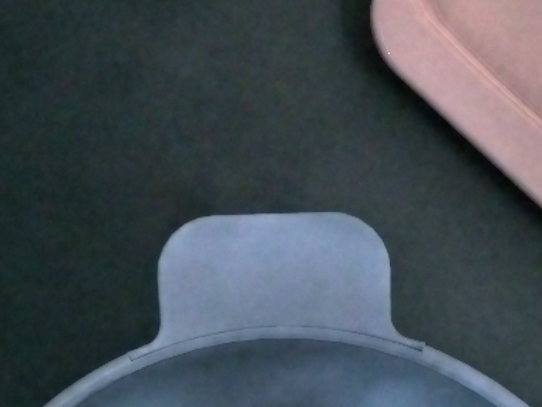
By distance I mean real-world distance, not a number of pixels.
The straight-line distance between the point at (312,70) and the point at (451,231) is 49 millimetres.
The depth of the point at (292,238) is 129 millimetres.
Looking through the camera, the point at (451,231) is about 183 millimetres away.
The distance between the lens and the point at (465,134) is 174 millimetres.
